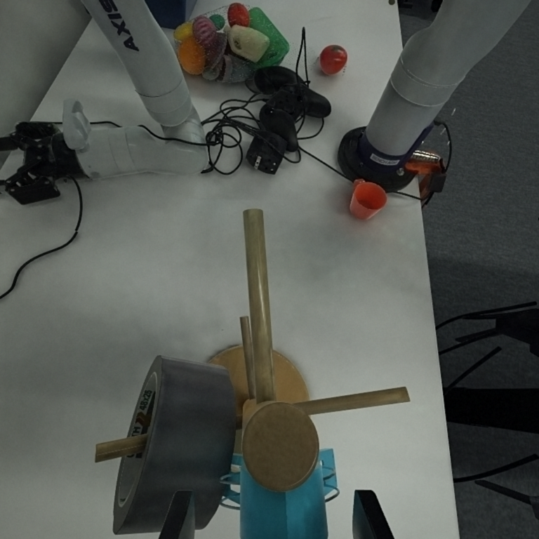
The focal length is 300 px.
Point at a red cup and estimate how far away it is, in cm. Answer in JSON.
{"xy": [371, 203], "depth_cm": 54.9}
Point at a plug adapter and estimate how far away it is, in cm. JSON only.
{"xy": [256, 153], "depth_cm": 52.3}
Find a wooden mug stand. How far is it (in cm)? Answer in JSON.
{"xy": [271, 450], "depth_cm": 8.5}
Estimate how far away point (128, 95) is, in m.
0.61
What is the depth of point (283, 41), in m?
0.62
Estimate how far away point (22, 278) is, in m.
0.45
